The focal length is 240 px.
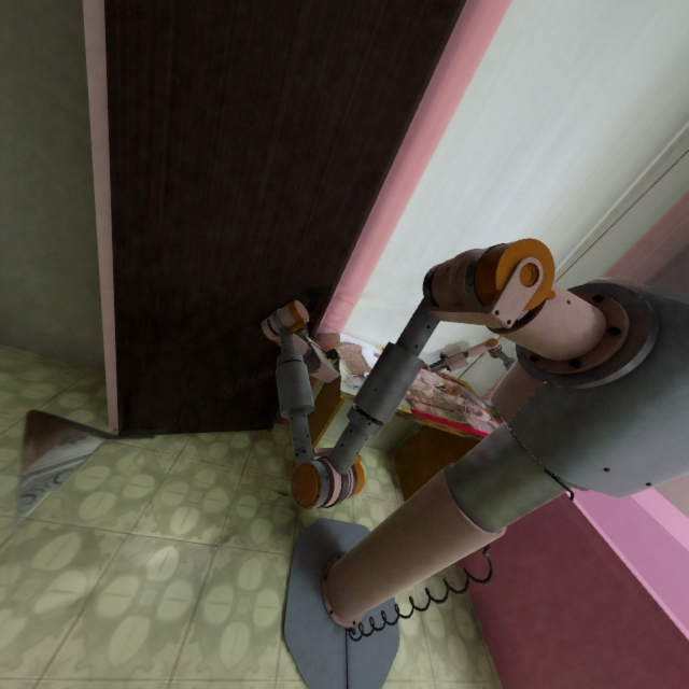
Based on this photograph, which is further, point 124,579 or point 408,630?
point 408,630

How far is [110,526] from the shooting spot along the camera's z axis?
84.6 cm

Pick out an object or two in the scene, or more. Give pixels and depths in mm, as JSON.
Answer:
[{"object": "large striped fabric panel", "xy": [432, 380], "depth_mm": 1140}]

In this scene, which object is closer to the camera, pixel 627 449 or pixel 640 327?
pixel 640 327

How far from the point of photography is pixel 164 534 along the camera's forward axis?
889 millimetres

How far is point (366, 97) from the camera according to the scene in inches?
25.66

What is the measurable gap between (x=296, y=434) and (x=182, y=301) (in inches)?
27.84

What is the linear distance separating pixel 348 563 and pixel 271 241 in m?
1.182

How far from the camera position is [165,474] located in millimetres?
1038

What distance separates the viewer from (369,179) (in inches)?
30.65

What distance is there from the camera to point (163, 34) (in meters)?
0.484

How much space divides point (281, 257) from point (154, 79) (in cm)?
46.2

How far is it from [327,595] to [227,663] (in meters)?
0.354

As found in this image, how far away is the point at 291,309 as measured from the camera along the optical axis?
49.4 centimetres

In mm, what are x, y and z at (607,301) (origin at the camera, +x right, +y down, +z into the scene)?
(365, -59, 326)

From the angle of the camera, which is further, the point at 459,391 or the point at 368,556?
the point at 459,391

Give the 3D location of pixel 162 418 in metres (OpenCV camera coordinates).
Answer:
(-0.839, 0.339, 1.083)

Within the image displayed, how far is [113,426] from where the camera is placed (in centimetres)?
109.0
